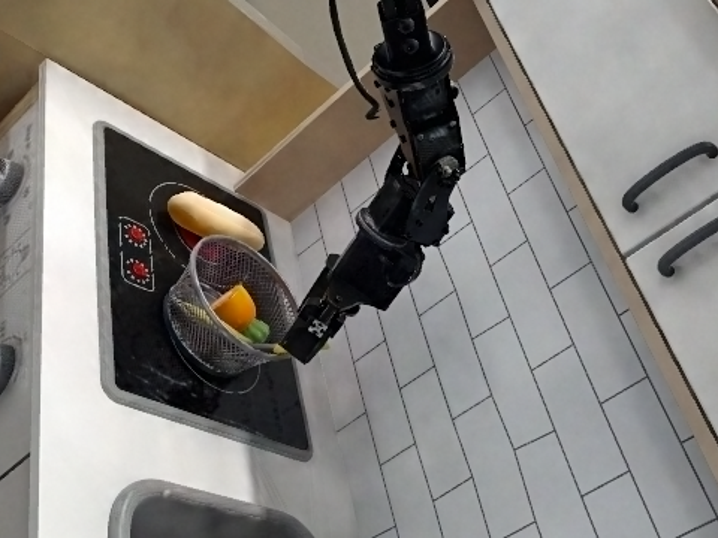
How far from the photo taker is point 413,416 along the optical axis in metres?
0.709

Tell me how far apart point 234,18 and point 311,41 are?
51.7 centimetres

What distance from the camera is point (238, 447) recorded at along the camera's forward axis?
0.654 m

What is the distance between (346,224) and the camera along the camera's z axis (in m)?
0.851

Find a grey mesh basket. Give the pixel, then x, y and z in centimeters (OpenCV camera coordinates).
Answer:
(207,350), at (-11.4, 6.1, 68.1)

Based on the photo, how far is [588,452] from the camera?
597mm

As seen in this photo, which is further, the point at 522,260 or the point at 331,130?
the point at 331,130

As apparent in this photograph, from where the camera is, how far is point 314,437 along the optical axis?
0.732 metres

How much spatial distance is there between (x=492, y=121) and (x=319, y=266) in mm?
212

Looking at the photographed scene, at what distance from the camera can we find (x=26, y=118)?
755mm

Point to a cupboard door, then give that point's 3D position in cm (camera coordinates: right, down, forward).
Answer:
(658,94), at (19.3, -11.2, 58.6)

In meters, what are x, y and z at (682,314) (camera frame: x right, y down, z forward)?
(0.184, 0.026, 0.519)

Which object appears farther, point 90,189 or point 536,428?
point 90,189

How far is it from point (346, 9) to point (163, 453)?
1050 millimetres

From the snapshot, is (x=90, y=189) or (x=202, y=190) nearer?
(x=90, y=189)

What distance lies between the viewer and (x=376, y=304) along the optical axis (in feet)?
2.074

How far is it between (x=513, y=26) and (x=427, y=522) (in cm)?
38.1

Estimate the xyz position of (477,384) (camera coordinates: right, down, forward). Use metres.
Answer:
(0.089, 0.086, 0.678)

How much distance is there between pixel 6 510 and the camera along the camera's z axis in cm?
53.6
